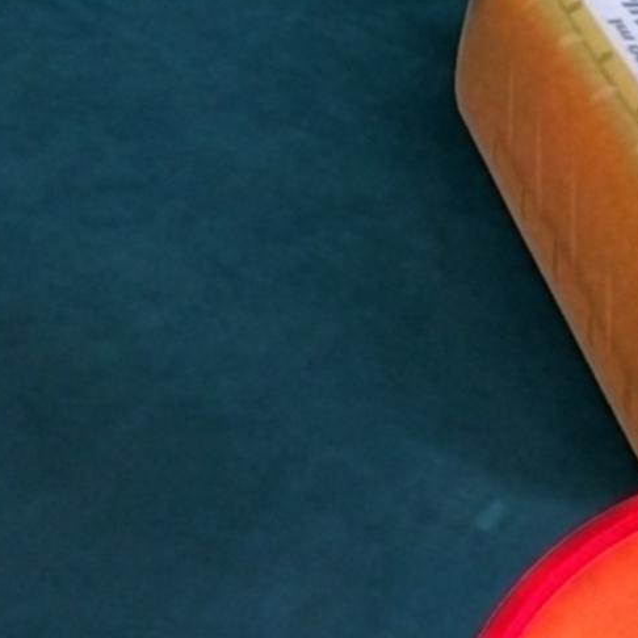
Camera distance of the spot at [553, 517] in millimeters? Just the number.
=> 361
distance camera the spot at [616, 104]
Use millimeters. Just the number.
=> 383
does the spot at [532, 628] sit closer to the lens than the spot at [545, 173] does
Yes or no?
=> yes
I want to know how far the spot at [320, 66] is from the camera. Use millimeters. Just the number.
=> 488
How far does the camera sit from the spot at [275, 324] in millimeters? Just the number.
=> 396
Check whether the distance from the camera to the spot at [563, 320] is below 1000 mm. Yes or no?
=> yes
